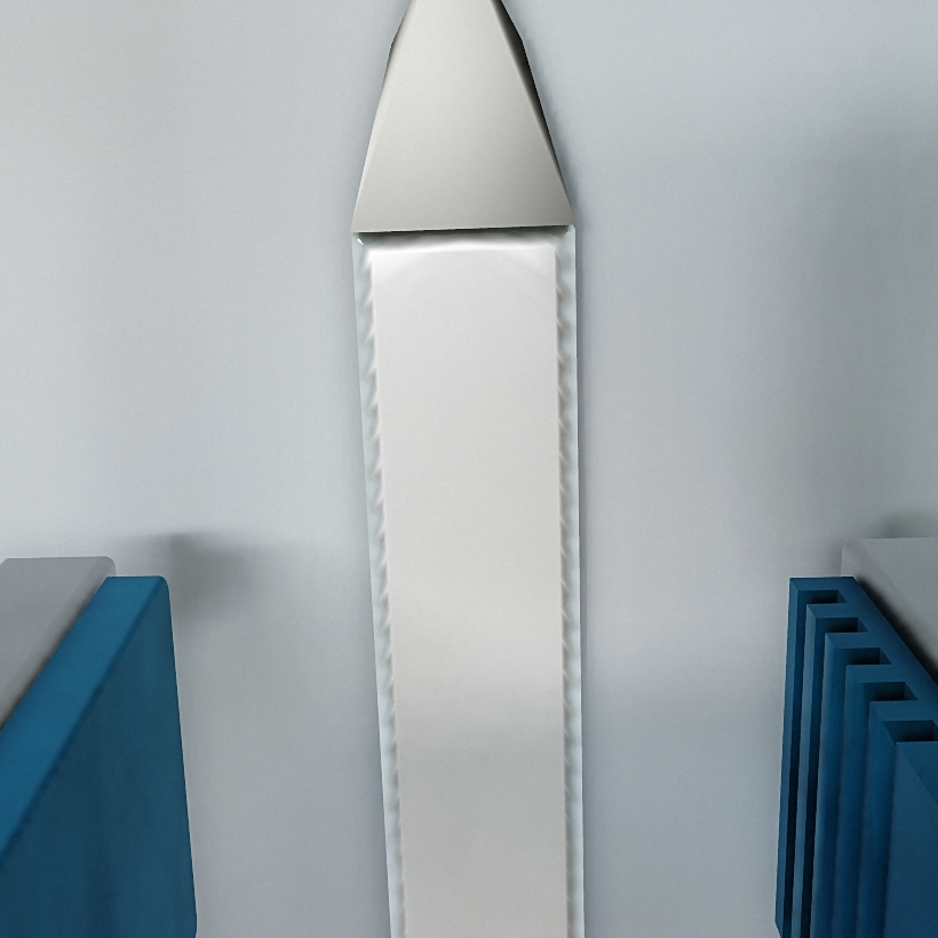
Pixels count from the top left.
<question>For this frame, decide whether the end effector is aligned with the trimming knife located at (452, 122) to within 5 cm. True or false?</question>
<answer>True</answer>
<question>Horizontal and vertical move so the jaws point at pixel (442, 451)?</question>
<answer>0.2 cm to the left, then 1.4 cm up</answer>
<question>fingertips to the trimming knife located at (452, 122), forward component along the approach axis only?</question>
<answer>1.2 cm</answer>
<question>How much should the claw move across and up or down to aim at pixel (415, 418)?</question>
<answer>0.4 cm to the left, then 1.6 cm up</answer>
<question>how far till the fingertips are even with pixel (415, 418)</question>
<answer>1.2 cm</answer>
<question>In gripper-forward terms, how far away is pixel (442, 451) from the tips?</question>
<answer>1.2 cm</answer>
